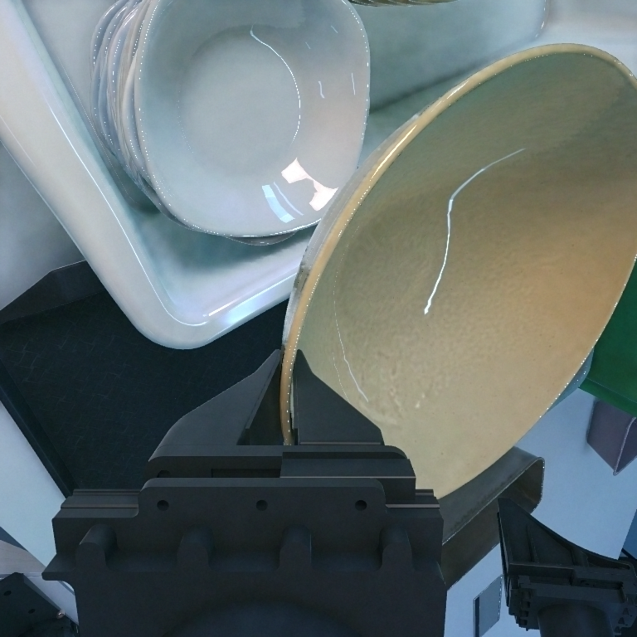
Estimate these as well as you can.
how far away is the spot at (415, 362) from the camera in this shot
Give it in inches.
11.6
Tell me if the spot at (452, 65) is nearer to the camera than 12 in.
Nope.
Is the spot at (104, 273) nearer the camera than the spot at (406, 92), or is it the reverse?
spot at (104, 273)
What is the depth value of the spot at (487, 99)? Give it in inches.
7.3
How much further from the lens than the spot at (453, 138) is the spot at (259, 51)? Give it in inches.
1.3
Could you work out the distance between the spot at (487, 99) and the spot at (453, 138)? Give it in inches.
1.3
How far is it from the spot at (452, 65) over to the spot at (415, 362)? Give it in inches.
12.2
